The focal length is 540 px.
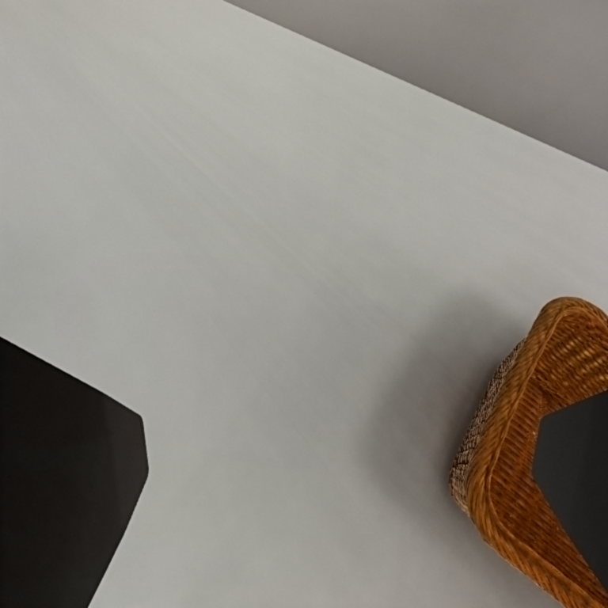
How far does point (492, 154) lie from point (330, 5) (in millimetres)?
222

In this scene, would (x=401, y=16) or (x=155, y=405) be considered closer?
(x=155, y=405)

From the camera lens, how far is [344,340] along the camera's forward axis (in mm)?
423

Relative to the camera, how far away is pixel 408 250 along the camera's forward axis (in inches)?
18.86

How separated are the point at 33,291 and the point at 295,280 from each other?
18.6 cm

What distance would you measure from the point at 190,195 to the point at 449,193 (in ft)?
0.818

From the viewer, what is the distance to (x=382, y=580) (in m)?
0.364

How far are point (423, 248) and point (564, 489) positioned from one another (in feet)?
1.368

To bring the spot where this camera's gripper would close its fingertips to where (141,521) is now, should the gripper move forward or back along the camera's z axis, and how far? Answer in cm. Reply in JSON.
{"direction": "forward", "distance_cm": 23.8}

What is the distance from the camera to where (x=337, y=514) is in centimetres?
37.1

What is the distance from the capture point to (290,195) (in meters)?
0.458

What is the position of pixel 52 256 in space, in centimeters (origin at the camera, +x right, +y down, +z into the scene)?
(-17.2, -3.2, 37.1)

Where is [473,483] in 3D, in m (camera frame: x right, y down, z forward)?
(0.096, 0.101, 0.307)

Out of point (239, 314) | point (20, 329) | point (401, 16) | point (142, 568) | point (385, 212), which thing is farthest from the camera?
point (401, 16)

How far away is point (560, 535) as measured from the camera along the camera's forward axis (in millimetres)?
405

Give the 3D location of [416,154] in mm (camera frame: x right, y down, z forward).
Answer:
(109, -145, 527)

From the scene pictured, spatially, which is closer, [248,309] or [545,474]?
[545,474]

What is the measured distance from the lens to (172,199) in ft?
1.375

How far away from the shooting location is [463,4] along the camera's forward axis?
51.1cm

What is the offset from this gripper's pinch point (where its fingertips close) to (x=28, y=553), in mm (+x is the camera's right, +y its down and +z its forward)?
(-34, 2, -36)

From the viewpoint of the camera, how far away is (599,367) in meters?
0.418

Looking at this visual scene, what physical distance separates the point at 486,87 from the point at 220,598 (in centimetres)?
54.6

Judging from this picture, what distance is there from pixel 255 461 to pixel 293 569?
0.235 ft

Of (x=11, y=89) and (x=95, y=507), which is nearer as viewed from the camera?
(x=95, y=507)

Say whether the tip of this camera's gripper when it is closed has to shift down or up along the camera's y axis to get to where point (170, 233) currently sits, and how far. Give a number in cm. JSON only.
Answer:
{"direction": "up", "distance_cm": 7.6}

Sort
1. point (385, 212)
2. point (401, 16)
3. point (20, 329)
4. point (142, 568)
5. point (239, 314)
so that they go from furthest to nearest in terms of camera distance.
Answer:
point (401, 16)
point (385, 212)
point (239, 314)
point (20, 329)
point (142, 568)

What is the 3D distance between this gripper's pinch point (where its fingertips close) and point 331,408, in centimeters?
31.2
